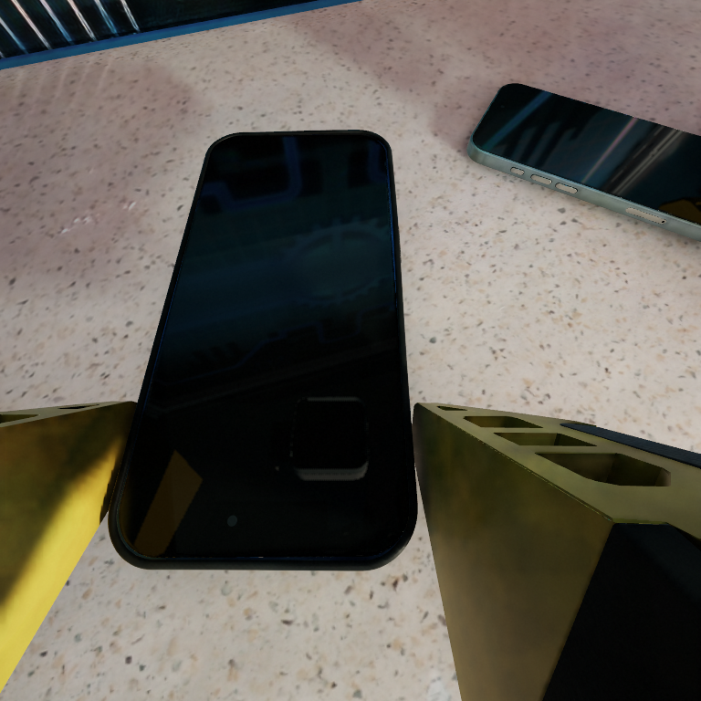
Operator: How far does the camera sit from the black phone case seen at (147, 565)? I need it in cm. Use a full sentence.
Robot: The camera is separated from the black phone case seen at (147, 565) by 6.6 centimetres.
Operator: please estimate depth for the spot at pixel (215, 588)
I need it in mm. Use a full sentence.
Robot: The camera sees the spot at pixel (215, 588) at a depth of 107 millimetres.
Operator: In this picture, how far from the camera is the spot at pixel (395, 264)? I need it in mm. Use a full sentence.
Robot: In camera coordinates, the spot at pixel (395, 264) has a depth of 95 millimetres.
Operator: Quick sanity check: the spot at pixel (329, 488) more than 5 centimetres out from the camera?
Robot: yes
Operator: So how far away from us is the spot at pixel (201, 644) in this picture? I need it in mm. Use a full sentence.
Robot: Seen from the camera, the spot at pixel (201, 644) lies at a depth of 101 millimetres.
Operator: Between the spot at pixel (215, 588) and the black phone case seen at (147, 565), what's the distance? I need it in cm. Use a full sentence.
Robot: The real-world distance between the spot at pixel (215, 588) and the black phone case seen at (147, 565) is approximately 5.6 centimetres.
